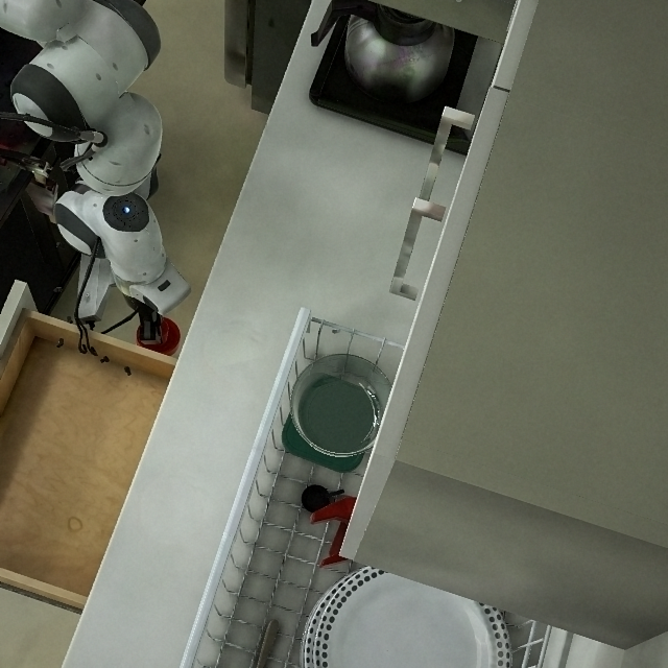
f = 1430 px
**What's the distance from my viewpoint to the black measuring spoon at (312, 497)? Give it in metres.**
2.03 m

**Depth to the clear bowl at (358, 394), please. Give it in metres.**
2.07 m

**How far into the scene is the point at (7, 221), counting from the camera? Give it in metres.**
2.93 m

